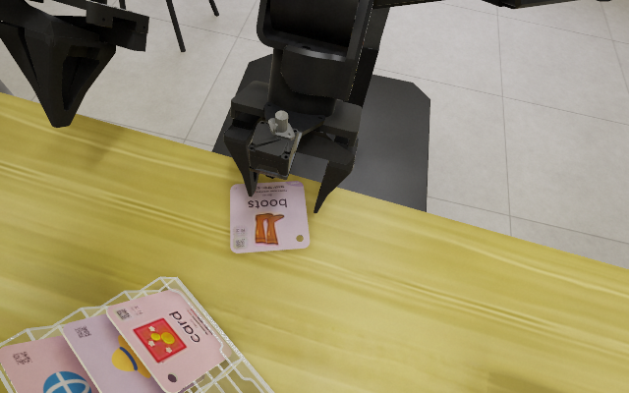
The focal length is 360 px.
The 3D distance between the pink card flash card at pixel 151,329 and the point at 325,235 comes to 7.0 inches.
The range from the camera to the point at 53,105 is 10.9 inches.
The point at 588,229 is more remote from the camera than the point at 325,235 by 35.7 inches.
